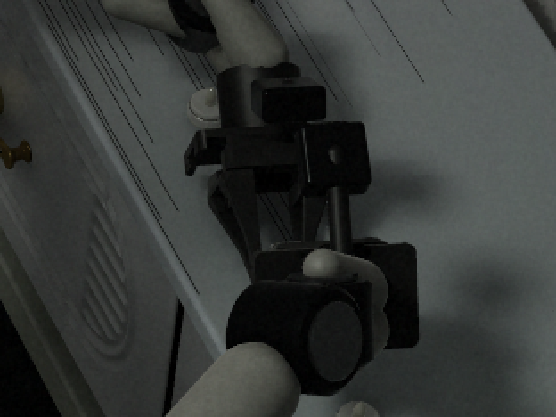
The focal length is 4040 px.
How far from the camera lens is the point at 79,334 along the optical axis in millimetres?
2964

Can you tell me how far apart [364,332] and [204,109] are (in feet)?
1.405

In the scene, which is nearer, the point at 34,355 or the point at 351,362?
the point at 351,362

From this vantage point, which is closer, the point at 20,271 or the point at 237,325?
the point at 237,325

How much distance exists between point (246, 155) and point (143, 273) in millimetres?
210

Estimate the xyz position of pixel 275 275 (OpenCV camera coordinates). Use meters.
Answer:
(-0.002, 0.041, 2.478)

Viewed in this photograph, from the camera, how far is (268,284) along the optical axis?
2.329m

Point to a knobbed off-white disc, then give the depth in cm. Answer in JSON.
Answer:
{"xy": [350, 416], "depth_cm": 256.2}

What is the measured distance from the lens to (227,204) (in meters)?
2.656

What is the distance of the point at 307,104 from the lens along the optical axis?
255.9 centimetres

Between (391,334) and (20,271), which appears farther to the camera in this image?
(20,271)

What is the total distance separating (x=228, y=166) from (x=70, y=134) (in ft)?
0.913

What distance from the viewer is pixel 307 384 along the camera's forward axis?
7.540 ft

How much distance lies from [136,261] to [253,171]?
0.203 metres

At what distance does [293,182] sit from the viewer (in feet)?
8.759

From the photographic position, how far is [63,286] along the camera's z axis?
2974 millimetres

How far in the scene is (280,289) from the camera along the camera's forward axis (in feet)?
7.600

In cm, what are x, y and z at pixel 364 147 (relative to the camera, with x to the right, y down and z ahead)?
(5.3, -3.8, 247.2)
